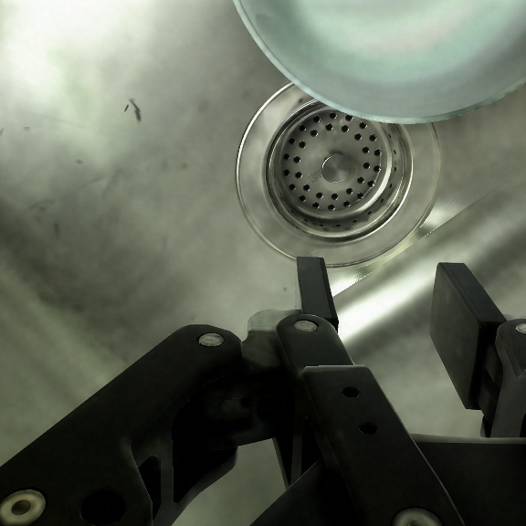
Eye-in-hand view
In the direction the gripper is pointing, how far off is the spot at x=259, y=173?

approx. 21.0 cm

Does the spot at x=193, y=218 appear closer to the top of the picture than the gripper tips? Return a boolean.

true

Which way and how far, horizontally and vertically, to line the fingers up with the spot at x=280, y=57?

left by 2.2 cm, up by 5.0 cm

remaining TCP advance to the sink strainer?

approx. 23.8 cm

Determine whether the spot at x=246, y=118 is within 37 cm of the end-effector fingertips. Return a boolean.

true

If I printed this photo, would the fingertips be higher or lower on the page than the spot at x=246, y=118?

lower

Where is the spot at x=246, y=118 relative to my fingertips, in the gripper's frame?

left by 4.0 cm, up by 1.3 cm, forward by 20.7 cm

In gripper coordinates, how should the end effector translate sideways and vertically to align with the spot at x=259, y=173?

left by 3.2 cm, down by 1.9 cm

